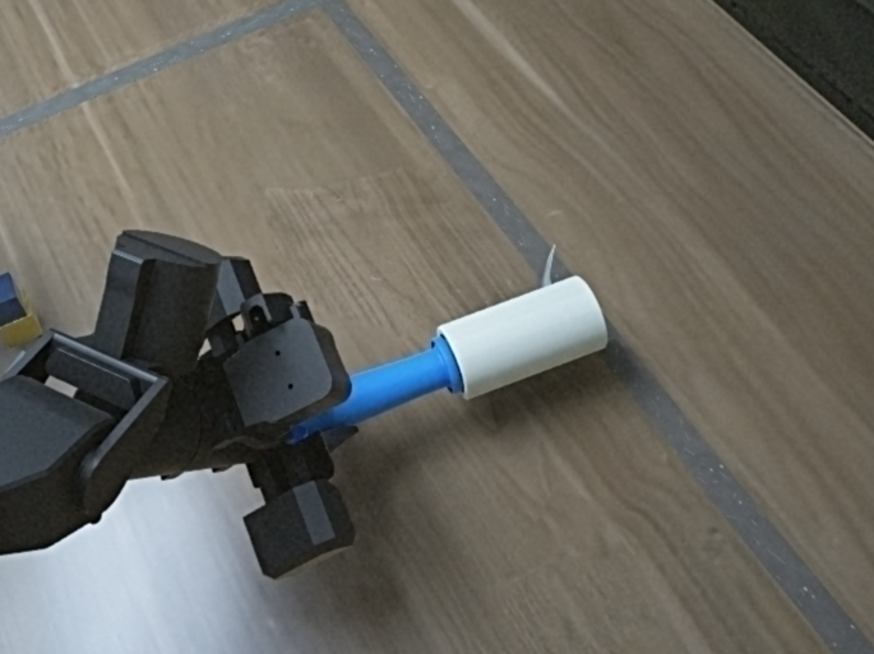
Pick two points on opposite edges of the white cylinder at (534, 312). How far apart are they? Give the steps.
Physical size ~ 9.4 cm
Endpoints: (452, 344), (590, 291)
Size in pixels = sqrt((590 - 452)**2 + (344 - 291)**2) = 148 px
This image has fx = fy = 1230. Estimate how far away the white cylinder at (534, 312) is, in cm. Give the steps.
Depth = focal length * physical size / size in pixels = 1230 * 9.4 / 148 = 78.1 cm
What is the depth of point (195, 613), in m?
0.770
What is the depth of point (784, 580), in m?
0.721
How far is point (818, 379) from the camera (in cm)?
79.8
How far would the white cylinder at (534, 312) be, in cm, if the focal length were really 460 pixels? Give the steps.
Depth = focal length * physical size / size in pixels = 460 * 9.4 / 148 = 29.2 cm
